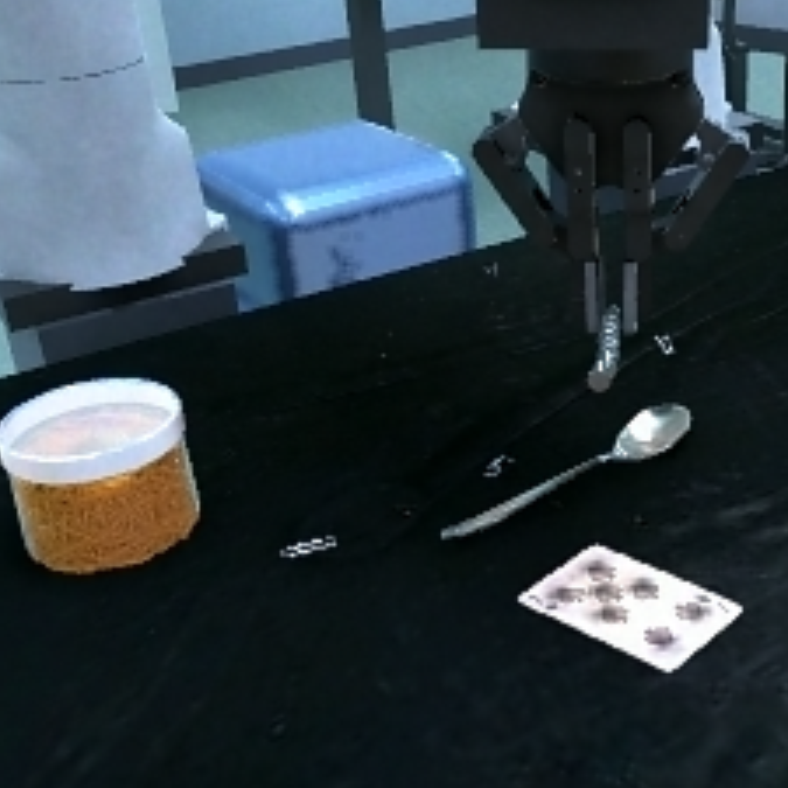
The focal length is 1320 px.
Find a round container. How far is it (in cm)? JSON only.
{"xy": [54, 523], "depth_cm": 61.7}
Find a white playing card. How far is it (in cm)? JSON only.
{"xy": [635, 593], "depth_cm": 59.3}
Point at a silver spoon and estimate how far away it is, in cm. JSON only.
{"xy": [656, 429], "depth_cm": 72.2}
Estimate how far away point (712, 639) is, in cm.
56.4
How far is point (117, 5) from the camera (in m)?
0.872
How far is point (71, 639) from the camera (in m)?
0.582
